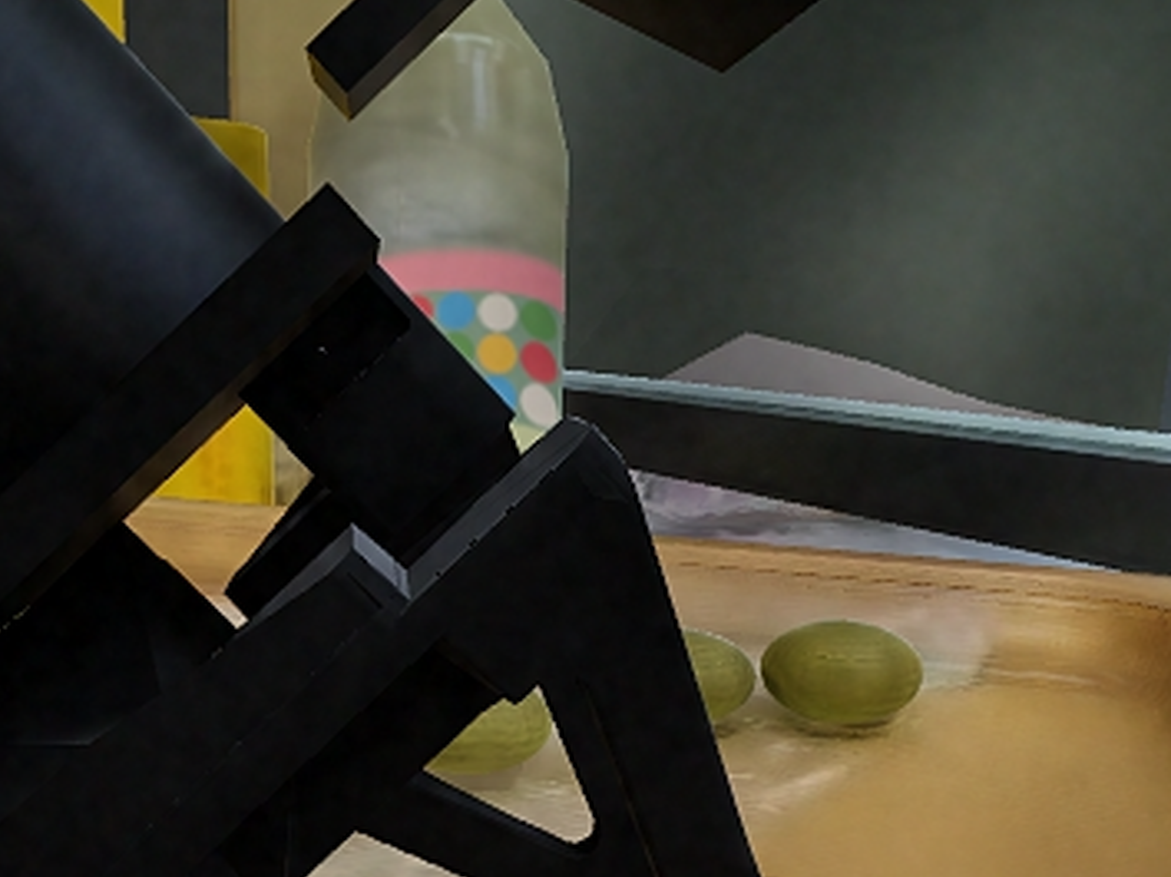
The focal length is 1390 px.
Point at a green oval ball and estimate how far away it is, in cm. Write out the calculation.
Location: (871, 690)
Edge pixels: (761, 671), (922, 671)
Size in the image = 922 - 761 = 161 px
Physical size ≈ 3.7 cm
Depth = focal length × physical size / size in the image = 1390 × 3.7 / 161 = 31.9 cm
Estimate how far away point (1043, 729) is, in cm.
33.2
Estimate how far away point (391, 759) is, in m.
0.128
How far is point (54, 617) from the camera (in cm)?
15.6
